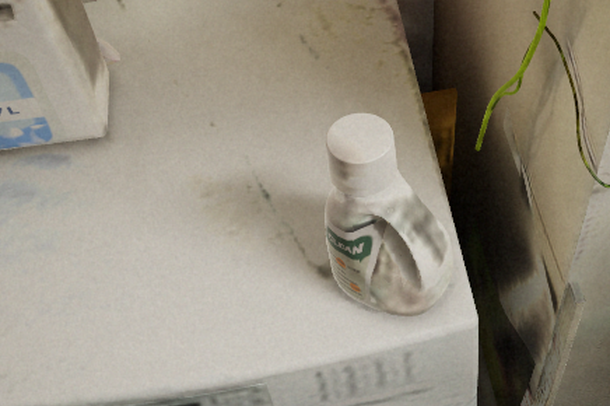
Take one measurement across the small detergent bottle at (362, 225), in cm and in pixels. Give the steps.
True size: about 11.2 cm
Edges: (327, 245), (418, 196)
Apparent size = sqrt((418 - 327)^2 + (245 - 196)^2) = 103 px
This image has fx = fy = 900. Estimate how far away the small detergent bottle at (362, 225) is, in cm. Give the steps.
Distance = focal length * true size / apparent size = 900 * 11.2 / 103 = 97.9 cm
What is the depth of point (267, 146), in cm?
118.5
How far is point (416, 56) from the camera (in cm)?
167.1
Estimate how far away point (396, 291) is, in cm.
98.9
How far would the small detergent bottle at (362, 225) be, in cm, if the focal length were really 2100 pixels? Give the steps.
Distance = focal length * true size / apparent size = 2100 * 11.2 / 103 = 228.3 cm
